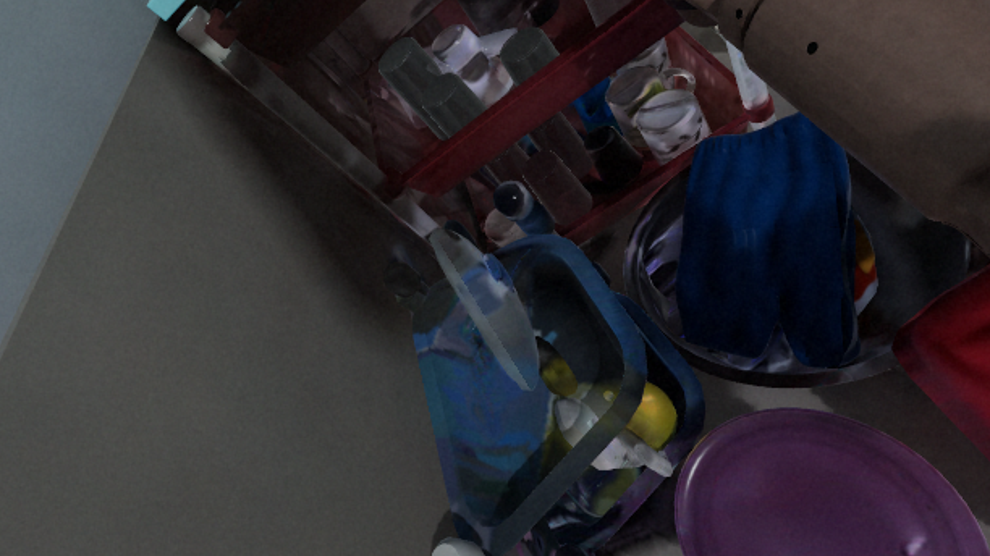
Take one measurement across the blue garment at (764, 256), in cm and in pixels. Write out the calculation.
Physical span ≈ 23.0 cm
Edges: (759, 129), (768, 340)
Apparent span = √((768 - 759)² + (340 - 129)²) = 211 px
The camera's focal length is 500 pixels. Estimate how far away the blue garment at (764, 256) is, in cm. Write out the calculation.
Distance = focal length · physical span / apparent span = 500 · 23.0 / 211 = 54.5 cm
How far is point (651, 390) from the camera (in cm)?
43.9
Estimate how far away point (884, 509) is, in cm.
31.1
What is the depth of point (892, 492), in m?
0.313
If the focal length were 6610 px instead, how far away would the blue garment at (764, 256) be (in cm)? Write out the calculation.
Distance = focal length · physical span / apparent span = 6610 · 23.0 / 211 = 720.5 cm
